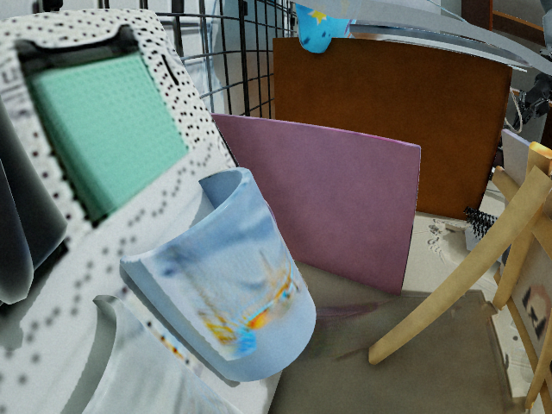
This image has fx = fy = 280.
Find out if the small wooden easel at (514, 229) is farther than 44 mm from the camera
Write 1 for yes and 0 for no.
1
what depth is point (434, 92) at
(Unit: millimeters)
Roughly 285 mm from the viewpoint.
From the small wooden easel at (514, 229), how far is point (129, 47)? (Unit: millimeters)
Just about 234 mm.
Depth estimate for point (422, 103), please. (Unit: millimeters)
I'd say 298 mm.
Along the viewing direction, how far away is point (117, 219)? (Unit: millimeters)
Estimated at 109 mm.
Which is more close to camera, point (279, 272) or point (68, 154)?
Point (68, 154), by the look of it.
